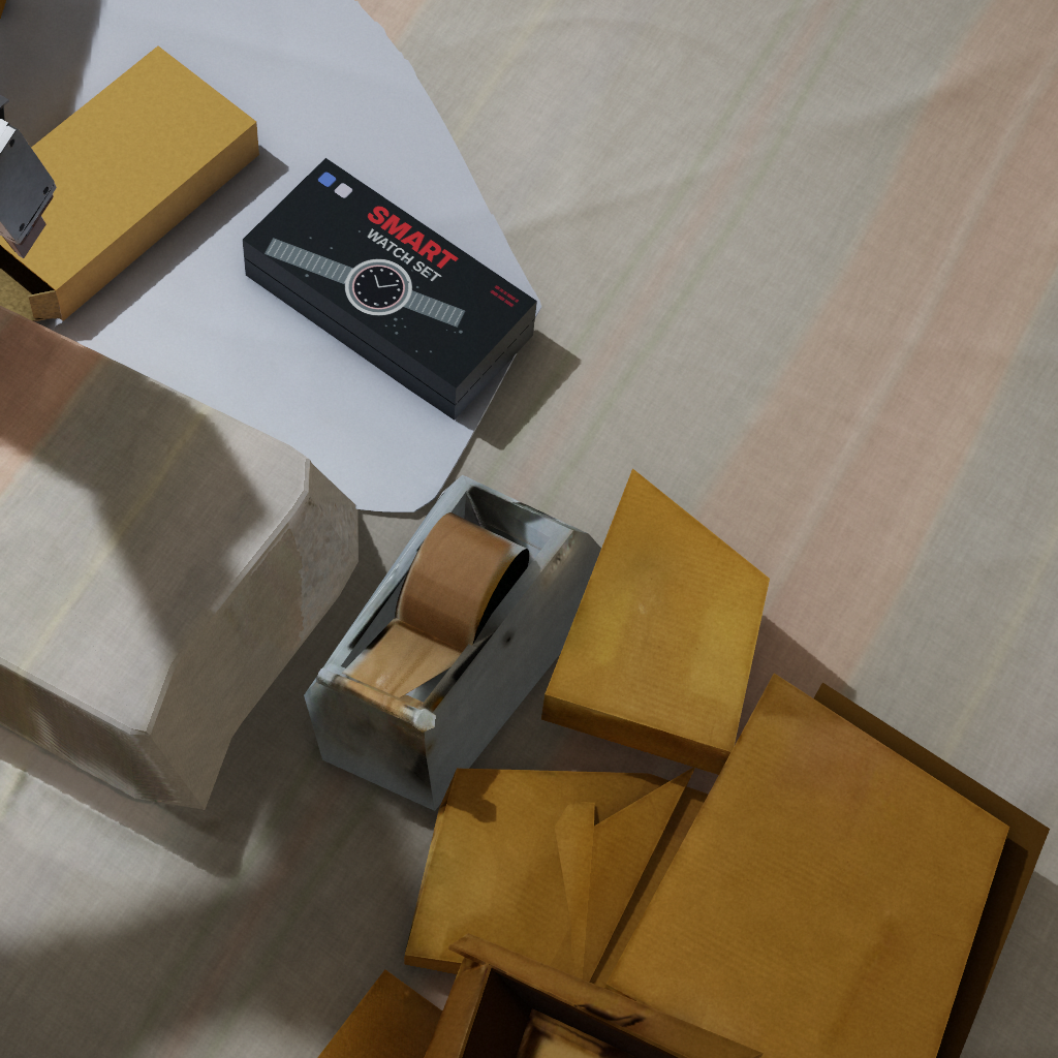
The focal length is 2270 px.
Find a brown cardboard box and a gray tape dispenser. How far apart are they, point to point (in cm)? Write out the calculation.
Brown cardboard box: pixel (671, 628), depth ~ 143.6 cm
Gray tape dispenser: pixel (460, 620), depth ~ 141.3 cm
Gap in the image plane ~ 13.3 cm
Depth gap = 143.6 - 141.3 = 2.3 cm
Total distance = sqrt(gap in the image plane**2 + depth gap**2) = sqrt(13.3**2 + 2.3**2) = 13.5 cm
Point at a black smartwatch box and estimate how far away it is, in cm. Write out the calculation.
Pixel: (330, 249)
Edges: (280, 202), (500, 355)
Size in pixels = sqrt((500 - 280)**2 + (355 - 202)**2) = 268 px
Actual size ~ 19.5 cm
Distance from the camera = focal length * actual size / size in pixels = 2270 * 19.5 / 268 = 165.2 cm
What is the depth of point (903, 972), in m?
1.339
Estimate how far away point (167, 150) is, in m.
1.622
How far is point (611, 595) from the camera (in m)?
1.445
